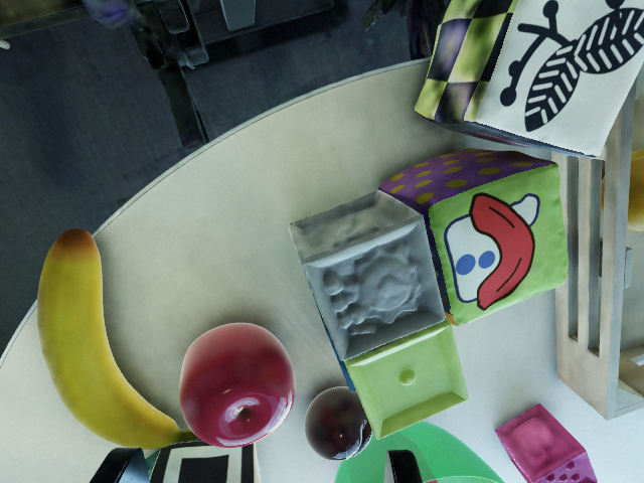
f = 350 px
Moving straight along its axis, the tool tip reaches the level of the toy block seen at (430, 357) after 7.4 centimetres.
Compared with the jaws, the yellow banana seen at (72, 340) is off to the left.
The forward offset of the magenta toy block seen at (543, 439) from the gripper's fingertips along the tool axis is 18.4 centimetres.
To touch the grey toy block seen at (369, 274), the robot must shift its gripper 3.5 centimetres to the right, 2.8 centimetres up and 6.4 centimetres forward.
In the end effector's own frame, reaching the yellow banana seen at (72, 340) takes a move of 13.5 centimetres to the left, 3.3 centimetres down and 10.8 centimetres forward.
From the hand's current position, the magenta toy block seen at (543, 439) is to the right.
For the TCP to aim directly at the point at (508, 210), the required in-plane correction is 11.3 centimetres to the right and 4.7 centimetres up.
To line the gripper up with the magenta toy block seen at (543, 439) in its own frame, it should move 22.3 centimetres to the right and 18.9 centimetres down.
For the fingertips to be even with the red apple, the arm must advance 9.5 centimetres.
